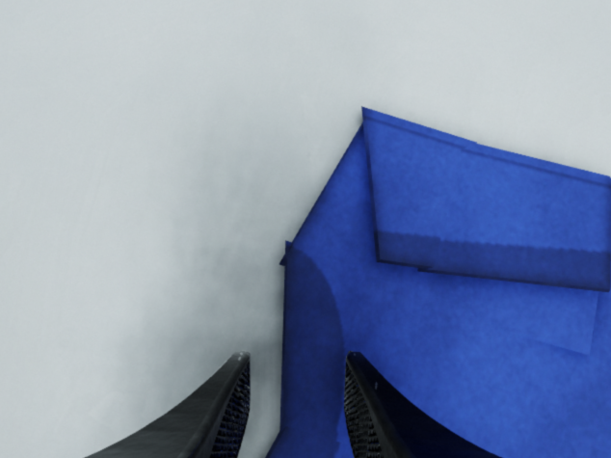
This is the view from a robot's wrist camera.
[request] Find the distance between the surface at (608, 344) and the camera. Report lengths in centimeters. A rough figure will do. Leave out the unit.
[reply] 14
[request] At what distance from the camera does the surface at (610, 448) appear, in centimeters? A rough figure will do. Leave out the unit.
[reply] 13
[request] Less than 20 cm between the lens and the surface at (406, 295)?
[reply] yes
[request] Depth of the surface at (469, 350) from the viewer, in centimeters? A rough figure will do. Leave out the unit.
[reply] 13
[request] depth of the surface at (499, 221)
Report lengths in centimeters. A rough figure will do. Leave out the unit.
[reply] 14
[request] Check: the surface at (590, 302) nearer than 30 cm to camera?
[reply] yes
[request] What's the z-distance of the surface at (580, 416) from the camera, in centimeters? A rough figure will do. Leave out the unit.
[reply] 13
